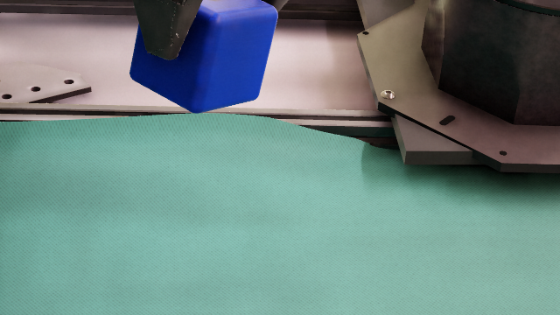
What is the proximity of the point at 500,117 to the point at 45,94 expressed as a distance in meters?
0.277

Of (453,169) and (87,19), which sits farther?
(87,19)

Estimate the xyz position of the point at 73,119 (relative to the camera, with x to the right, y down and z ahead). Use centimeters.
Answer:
(-11.6, -2.1, 63.7)

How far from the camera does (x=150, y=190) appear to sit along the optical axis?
61.5cm

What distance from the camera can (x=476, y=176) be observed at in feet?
2.165

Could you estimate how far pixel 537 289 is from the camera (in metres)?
0.579

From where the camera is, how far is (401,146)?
0.644m

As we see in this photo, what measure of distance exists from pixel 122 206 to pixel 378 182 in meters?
0.148

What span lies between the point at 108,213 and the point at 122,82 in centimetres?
14.7

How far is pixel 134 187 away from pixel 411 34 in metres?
0.229

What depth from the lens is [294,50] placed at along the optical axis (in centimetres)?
77.5

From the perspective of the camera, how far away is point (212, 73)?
0.427 meters

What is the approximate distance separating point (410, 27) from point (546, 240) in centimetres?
19.7

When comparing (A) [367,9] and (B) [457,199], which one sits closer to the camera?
(B) [457,199]

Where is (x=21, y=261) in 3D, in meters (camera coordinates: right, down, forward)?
(-0.131, 0.053, 0.574)

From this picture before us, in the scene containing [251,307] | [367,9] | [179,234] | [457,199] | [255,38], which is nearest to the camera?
[255,38]

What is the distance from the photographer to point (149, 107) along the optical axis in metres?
0.668

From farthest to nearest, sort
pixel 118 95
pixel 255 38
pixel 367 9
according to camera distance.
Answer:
pixel 367 9
pixel 118 95
pixel 255 38

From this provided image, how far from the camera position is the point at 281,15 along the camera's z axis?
0.809 metres

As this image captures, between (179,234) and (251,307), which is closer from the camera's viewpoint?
(251,307)

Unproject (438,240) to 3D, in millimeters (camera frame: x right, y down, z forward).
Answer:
(85, 44, 608)

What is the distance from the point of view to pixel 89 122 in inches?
25.15

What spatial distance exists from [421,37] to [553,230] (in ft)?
0.580
